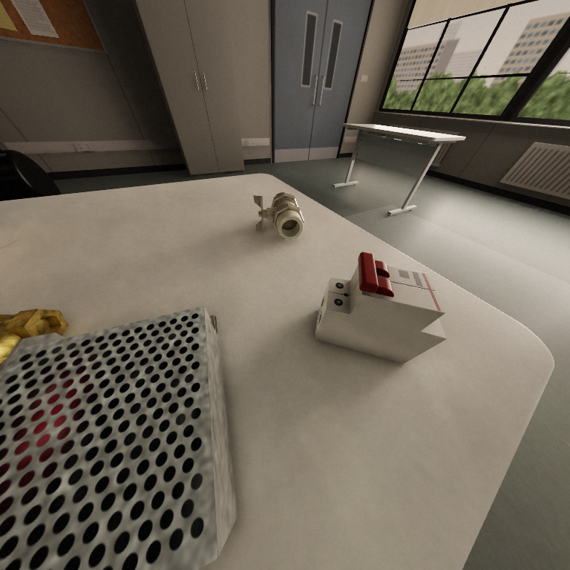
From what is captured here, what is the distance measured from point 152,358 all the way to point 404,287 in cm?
15.4

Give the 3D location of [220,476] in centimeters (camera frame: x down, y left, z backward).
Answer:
(8.4, 2.8, -7.3)

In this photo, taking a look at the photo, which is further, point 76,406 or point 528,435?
point 528,435

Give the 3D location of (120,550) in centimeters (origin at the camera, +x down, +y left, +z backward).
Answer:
(8.6, 5.4, -5.4)

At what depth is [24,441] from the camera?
7.0 cm

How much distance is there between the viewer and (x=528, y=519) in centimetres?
54.9

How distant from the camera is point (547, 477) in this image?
615mm

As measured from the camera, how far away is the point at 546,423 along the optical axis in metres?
0.725

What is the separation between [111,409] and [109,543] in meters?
0.043

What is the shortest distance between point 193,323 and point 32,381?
76 mm

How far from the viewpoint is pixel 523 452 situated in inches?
25.93

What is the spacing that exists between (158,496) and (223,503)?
2.5 centimetres

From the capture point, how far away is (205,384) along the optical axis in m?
0.087

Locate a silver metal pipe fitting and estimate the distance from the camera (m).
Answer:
(291, 217), 0.219 m

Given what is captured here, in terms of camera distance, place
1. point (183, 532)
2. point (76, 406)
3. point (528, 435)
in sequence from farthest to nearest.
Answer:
point (528, 435), point (76, 406), point (183, 532)

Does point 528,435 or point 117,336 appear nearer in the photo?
point 117,336

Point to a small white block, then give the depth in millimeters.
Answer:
[372, 306], 102 millimeters

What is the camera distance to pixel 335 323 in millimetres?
125

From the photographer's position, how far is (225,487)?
0.250ft
